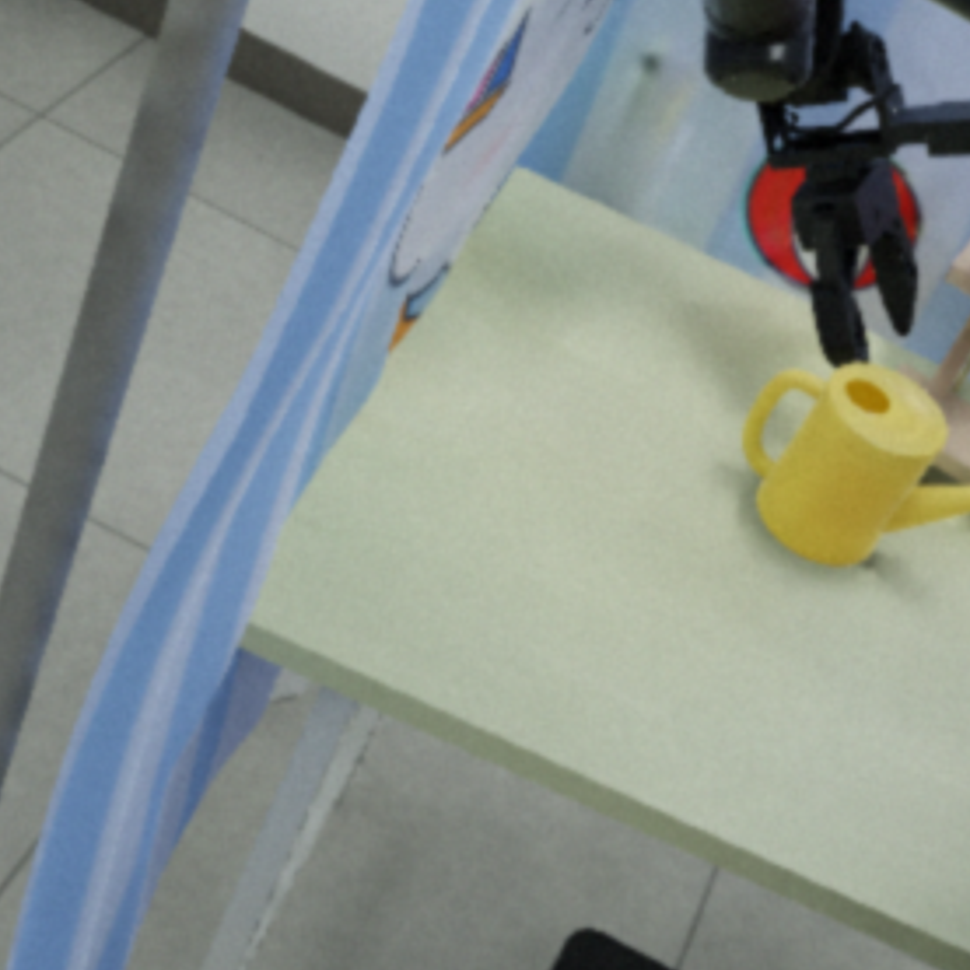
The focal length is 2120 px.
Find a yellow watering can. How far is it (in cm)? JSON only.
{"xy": [870, 474], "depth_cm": 147.7}
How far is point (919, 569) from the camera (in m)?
1.570
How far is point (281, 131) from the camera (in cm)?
299.3
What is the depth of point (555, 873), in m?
2.175
